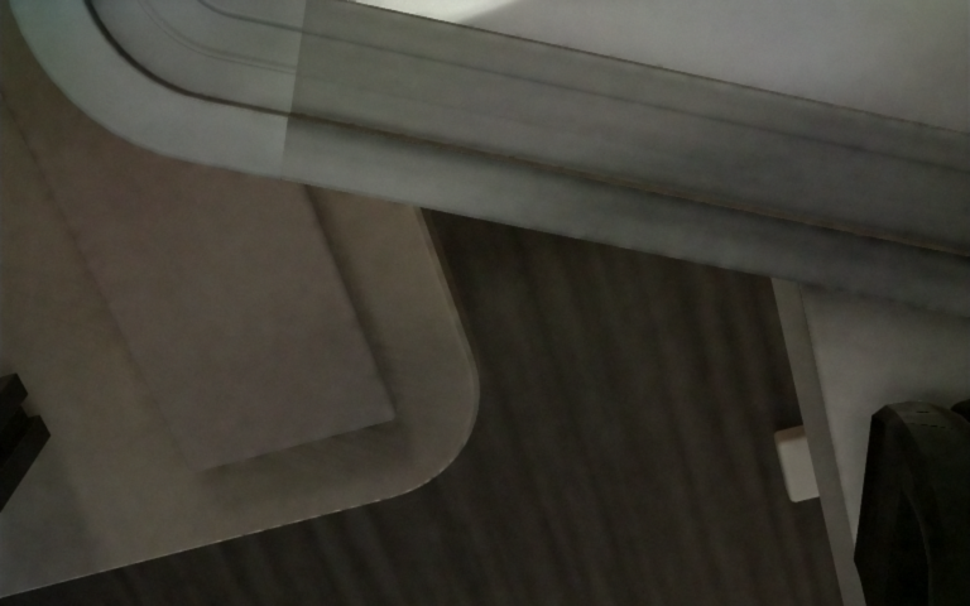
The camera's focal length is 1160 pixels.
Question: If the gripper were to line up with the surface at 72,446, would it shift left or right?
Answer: left

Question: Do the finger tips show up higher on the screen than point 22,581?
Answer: yes

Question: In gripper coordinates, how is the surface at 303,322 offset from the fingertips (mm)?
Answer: left 117, down 118, forward 274

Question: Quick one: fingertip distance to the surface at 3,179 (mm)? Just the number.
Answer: 368

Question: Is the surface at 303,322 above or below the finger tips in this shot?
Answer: above

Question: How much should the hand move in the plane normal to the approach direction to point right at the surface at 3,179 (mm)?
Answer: left 222, down 68

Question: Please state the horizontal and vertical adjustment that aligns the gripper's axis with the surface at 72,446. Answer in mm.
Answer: left 214, down 180

